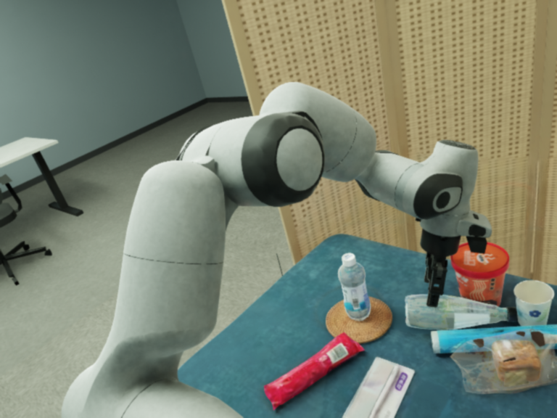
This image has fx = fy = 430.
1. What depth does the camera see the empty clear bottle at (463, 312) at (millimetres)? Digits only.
919
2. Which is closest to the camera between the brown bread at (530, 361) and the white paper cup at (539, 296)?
brown bread
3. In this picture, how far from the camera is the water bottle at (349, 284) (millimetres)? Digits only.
965
